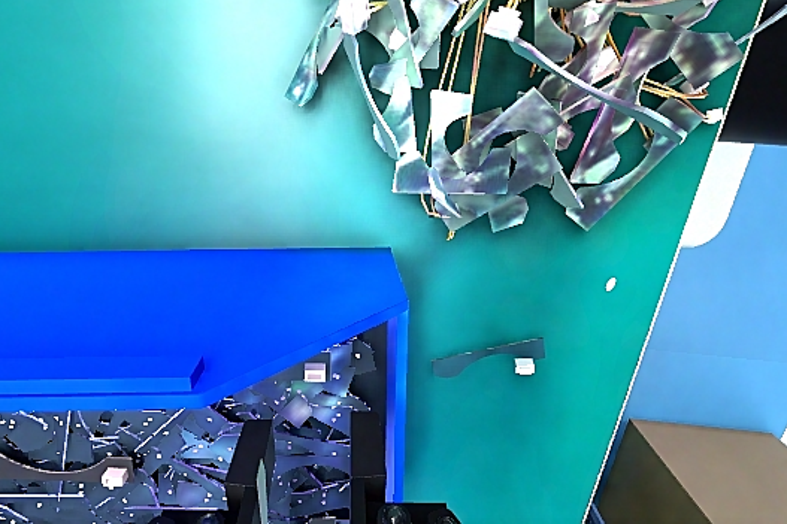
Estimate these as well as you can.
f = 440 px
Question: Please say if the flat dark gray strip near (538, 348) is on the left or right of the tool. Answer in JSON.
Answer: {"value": "right"}

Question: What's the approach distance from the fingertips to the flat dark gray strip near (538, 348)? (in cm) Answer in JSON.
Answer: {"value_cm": 6.4}

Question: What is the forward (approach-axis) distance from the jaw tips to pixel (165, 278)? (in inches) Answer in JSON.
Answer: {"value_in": 1.5}

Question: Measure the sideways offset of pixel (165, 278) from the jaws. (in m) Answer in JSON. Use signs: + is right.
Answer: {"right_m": -0.049}

